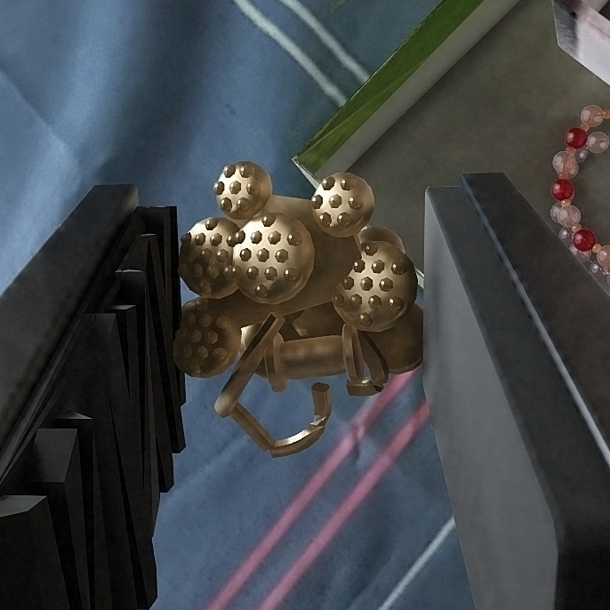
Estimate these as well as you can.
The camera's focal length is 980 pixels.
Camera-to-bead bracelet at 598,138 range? Approx. 13.8 inches.
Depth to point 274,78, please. Approx. 15.0 inches.
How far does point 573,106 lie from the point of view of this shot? Approx. 14.3 inches.
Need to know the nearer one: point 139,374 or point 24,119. Point 139,374.
